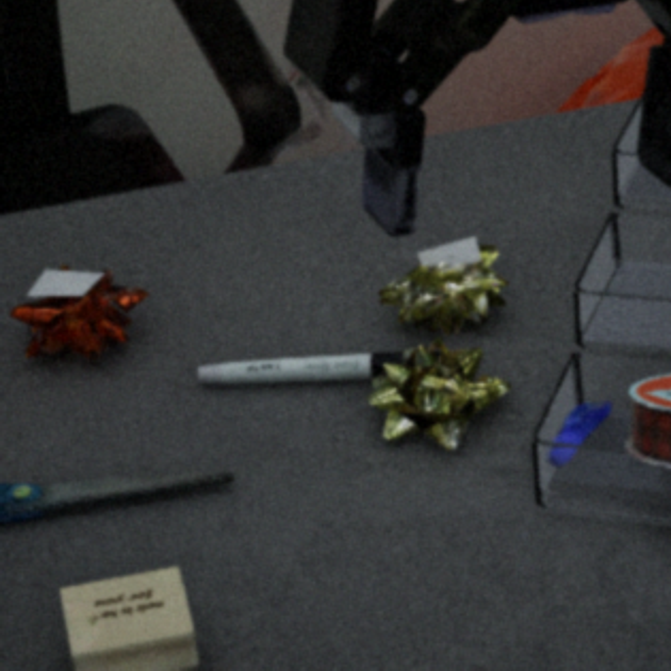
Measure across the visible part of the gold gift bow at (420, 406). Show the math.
True size ≈ 6.0 cm
Endpoints: (390, 440), (471, 349)
Apparent size = √((471 − 390)² + (440 − 349)²) = 122 px
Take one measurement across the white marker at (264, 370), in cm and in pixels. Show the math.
True size ≈ 8.5 cm
Endpoints: (198, 373), (370, 366)
Apparent size = √((370 − 198)² + (373 − 366)²) = 172 px
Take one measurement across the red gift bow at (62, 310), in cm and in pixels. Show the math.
True size ≈ 5.7 cm
Endpoints: (12, 309), (125, 313)
Apparent size = √((125 − 12)² + (313 − 309)²) = 113 px
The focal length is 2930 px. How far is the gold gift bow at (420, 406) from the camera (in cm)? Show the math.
Distance from the camera = focal length × true size ÷ apparent size = 2930 × 6.0 ÷ 122 = 144.1 cm
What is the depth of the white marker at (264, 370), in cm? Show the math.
Distance from the camera = focal length × true size ÷ apparent size = 2930 × 8.5 ÷ 172 = 144.8 cm
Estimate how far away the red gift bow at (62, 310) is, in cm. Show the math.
Distance from the camera = focal length × true size ÷ apparent size = 2930 × 5.7 ÷ 113 = 147.8 cm
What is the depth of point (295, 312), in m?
1.493
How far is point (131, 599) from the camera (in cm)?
123.9
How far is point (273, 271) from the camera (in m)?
1.531
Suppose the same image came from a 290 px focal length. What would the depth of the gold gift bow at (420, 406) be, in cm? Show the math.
Distance from the camera = focal length × true size ÷ apparent size = 290 × 6.0 ÷ 122 = 14.3 cm
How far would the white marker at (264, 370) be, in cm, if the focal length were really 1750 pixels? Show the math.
Distance from the camera = focal length × true size ÷ apparent size = 1750 × 8.5 ÷ 172 = 86.5 cm
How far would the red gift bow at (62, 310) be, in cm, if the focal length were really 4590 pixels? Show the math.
Distance from the camera = focal length × true size ÷ apparent size = 4590 × 5.7 ÷ 113 = 231.5 cm
